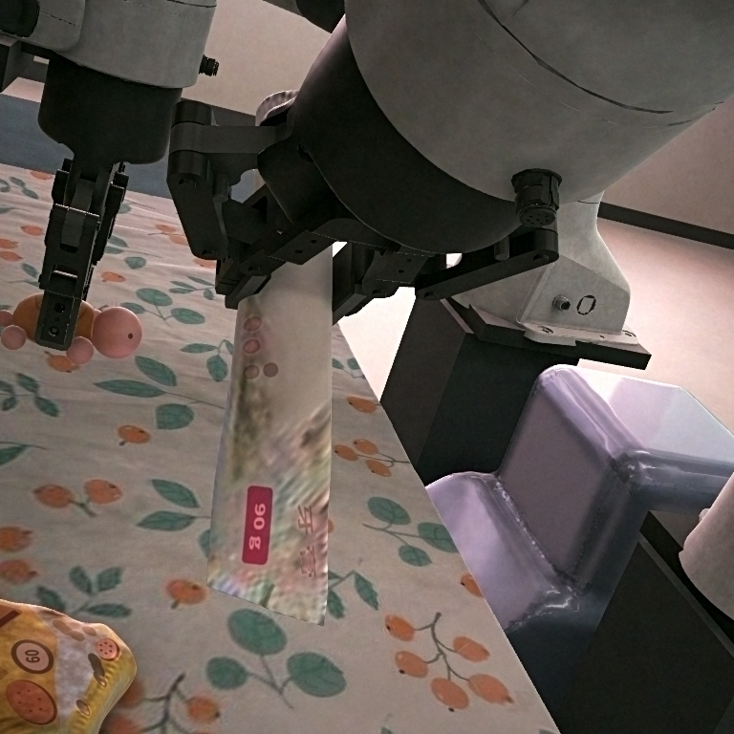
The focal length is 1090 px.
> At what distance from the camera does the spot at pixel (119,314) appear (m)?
The spot at pixel (119,314) sits 0.681m from the camera.
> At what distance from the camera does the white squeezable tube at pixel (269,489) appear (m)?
The white squeezable tube at pixel (269,489) sits 0.387m from the camera.
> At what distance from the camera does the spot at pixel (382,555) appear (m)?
The spot at pixel (382,555) sits 0.676m from the camera.
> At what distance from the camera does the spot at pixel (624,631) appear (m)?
The spot at pixel (624,631) sits 0.804m from the camera.
